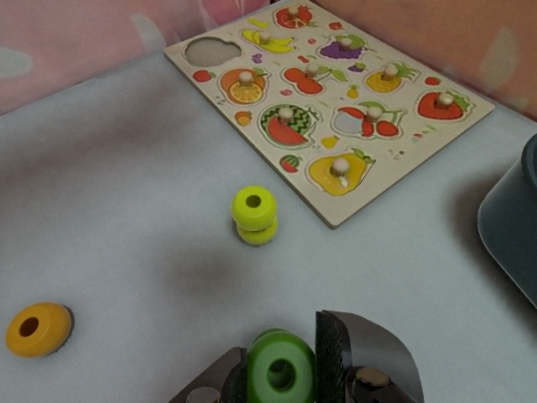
To be aimed dead at the yellow-green bead @ column 247, row 201, I should move in my camera view up.
The off-center distance of the wooden fruit puzzle board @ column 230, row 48 from the gripper centerline is 5.2 centimetres to the left.
Looking down the gripper's axis, the fingertips are behind the yellow-green bead @ column 247, row 201 by 7.1 centimetres.
From the fingertips, the distance to the yellow-orange bead @ column 51, row 318 comes to 14.3 centimetres.
The approach depth from the fingertips to the wooden fruit puzzle board is about 22.0 centimetres.
From the hand's current position, the yellow-green bead @ column 247, row 201 is to the left.
